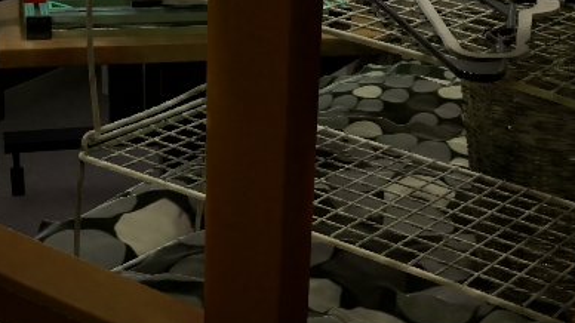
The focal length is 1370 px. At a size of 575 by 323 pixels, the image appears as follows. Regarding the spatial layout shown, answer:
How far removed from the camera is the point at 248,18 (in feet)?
3.155

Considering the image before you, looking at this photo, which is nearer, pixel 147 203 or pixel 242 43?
pixel 242 43

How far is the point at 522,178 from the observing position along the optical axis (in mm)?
1412

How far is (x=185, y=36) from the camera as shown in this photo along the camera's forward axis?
214.6 centimetres

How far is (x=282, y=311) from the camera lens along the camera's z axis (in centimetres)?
104.7

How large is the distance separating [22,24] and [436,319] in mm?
1005

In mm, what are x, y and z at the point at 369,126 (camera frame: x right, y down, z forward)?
(112, -47, 1853)

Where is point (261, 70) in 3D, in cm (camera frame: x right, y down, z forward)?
(-1.8, -6.5, 97.1)

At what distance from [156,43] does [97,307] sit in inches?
39.23

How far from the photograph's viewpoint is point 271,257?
1.027 meters

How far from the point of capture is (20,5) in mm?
2243

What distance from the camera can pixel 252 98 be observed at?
98.5cm

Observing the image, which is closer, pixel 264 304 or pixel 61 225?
pixel 264 304

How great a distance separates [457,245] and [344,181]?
0.189 m

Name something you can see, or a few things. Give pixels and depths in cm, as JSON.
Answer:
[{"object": "white clothes hanger", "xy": [537, 12], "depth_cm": 123.2}, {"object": "white wire rack", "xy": [377, 257], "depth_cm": 119.3}, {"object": "black clothes hanger", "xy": [463, 71], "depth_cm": 104.2}]

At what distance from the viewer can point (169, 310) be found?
1164 mm

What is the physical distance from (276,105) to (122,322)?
0.276m
